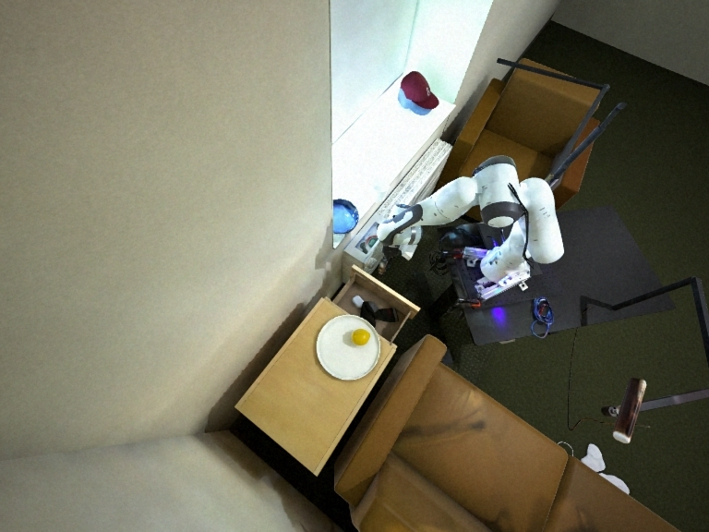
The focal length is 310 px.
What distance is the white plate seen at column 350, row 364 from the camera at?
1278 millimetres
How far is the point at column 210, row 511 from where the picture was taken?
858 millimetres
The point at column 590, row 482 is how far from the camera?
1399 millimetres
